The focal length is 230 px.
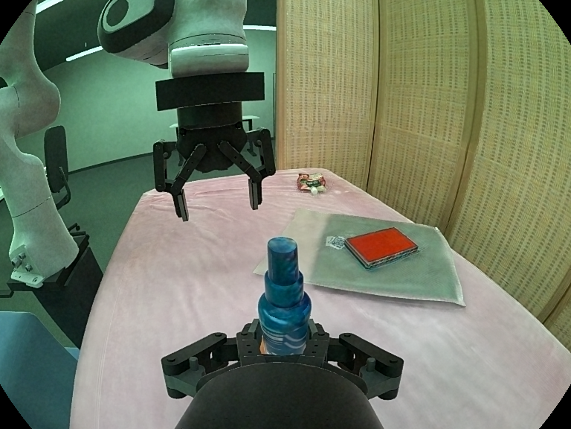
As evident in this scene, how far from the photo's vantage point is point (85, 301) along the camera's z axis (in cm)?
34.2

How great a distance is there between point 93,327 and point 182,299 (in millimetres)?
161

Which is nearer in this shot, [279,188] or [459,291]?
[459,291]

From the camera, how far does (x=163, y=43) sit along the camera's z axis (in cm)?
18.3

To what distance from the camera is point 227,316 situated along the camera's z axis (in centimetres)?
28.7

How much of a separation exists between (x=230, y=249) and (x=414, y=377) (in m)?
0.372

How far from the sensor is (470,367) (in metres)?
0.178

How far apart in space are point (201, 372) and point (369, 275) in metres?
0.300

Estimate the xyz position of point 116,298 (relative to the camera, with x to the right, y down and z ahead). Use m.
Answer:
(-0.280, 0.139, 0.289)

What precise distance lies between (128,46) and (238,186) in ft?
1.895

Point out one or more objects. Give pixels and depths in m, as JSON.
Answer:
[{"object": "blue spray bottle", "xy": [279, 327], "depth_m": 0.149}]

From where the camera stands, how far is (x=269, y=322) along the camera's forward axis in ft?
0.496

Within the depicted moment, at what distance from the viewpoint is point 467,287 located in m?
0.306

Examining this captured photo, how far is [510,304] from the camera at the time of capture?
24.5cm

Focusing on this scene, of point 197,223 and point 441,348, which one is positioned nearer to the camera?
point 441,348

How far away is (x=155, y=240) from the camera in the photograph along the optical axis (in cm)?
44.5

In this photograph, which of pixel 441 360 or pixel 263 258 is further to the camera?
pixel 263 258

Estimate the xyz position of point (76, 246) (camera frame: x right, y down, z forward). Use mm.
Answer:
(-474, 72, 364)
